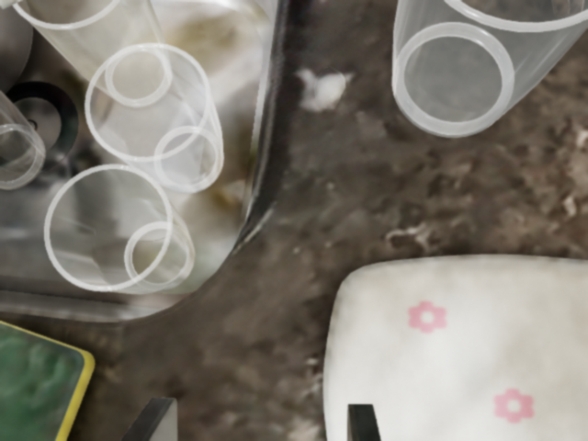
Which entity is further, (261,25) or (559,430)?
(261,25)

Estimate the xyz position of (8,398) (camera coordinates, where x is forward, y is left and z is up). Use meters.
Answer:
(0.275, 0.137, -0.085)

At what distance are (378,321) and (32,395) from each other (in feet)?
0.564

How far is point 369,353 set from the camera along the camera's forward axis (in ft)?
0.941

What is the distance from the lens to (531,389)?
0.279 metres

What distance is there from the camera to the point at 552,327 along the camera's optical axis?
285 millimetres

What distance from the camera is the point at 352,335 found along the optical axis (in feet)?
0.948

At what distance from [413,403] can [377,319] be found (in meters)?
0.044

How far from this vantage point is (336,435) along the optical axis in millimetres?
280

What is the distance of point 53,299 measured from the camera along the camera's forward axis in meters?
0.433

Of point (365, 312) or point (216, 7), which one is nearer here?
point (365, 312)

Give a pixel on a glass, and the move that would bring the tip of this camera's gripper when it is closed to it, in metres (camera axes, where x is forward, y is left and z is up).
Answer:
(116, 210), offset (0.271, 0.124, 0.065)

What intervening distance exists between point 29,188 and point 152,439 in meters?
0.410

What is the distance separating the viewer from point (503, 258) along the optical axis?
29.5 centimetres

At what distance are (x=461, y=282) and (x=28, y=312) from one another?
242mm

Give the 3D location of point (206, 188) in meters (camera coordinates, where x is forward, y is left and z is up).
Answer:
(0.476, 0.073, 0.026)

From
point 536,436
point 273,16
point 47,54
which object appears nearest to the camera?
point 536,436

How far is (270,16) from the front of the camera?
48.8cm
